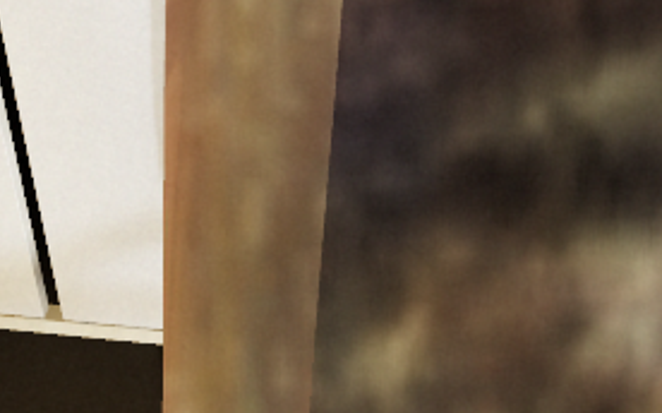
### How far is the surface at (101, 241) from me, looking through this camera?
147.2 cm.

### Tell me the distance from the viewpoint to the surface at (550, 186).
10.9 cm.

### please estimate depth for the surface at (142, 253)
147.1 cm.

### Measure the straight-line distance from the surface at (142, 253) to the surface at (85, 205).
7.1 cm.

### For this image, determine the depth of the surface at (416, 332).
11.0 cm.

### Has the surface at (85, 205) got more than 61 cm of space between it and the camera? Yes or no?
Yes.

